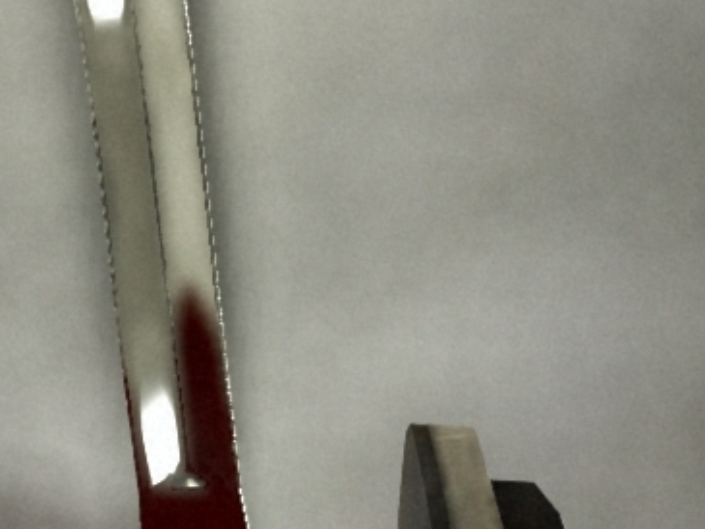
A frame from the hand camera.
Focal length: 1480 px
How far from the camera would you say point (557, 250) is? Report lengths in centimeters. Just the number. 27.2
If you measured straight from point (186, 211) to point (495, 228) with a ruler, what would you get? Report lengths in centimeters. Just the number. 5.6
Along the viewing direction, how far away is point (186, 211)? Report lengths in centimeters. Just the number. 25.4
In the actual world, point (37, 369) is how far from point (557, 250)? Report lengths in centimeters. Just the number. 10.0
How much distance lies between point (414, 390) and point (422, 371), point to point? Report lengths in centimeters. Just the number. 0.5
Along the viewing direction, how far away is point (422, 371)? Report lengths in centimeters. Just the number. 28.3
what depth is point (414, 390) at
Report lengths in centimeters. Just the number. 28.5
